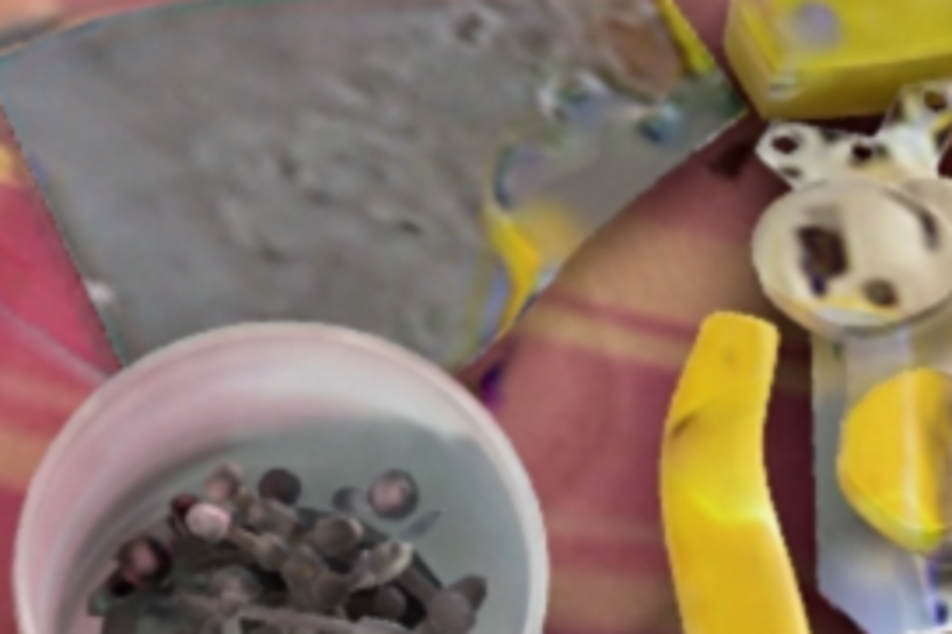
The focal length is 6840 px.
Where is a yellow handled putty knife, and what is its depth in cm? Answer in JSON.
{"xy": [309, 180], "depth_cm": 97.9}
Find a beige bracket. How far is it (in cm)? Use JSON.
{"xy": [897, 257], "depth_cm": 96.7}
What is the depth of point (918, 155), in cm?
98.4
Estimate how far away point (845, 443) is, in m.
0.938
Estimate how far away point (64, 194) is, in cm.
97.3
